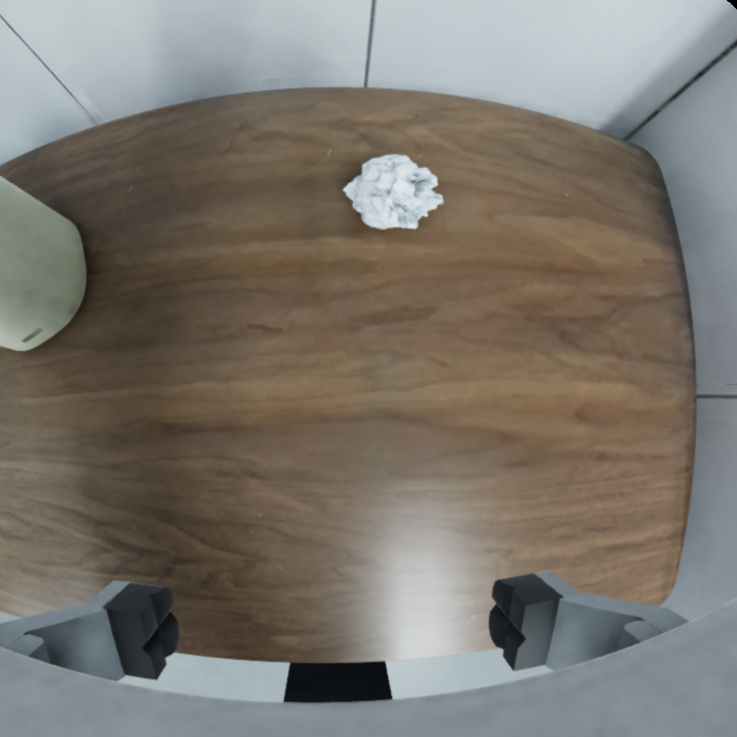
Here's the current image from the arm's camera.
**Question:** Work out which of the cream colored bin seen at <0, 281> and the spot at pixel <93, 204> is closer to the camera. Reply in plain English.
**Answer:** The cream colored bin seen at <0, 281> is closer.

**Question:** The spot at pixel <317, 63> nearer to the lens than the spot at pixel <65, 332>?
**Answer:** no

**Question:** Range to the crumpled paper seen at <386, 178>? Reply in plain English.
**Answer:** 0.283 m.

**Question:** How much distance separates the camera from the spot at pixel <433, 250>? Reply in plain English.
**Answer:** Estimated at 0.344 m.

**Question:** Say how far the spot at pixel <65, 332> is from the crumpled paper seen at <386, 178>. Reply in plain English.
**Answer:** 0.330 m or so.

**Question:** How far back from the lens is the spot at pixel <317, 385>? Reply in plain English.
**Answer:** It's about 0.325 m away.

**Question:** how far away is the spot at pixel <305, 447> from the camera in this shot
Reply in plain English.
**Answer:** Estimated at 0.320 m.

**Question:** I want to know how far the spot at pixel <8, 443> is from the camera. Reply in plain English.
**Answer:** Estimated at 0.293 m.

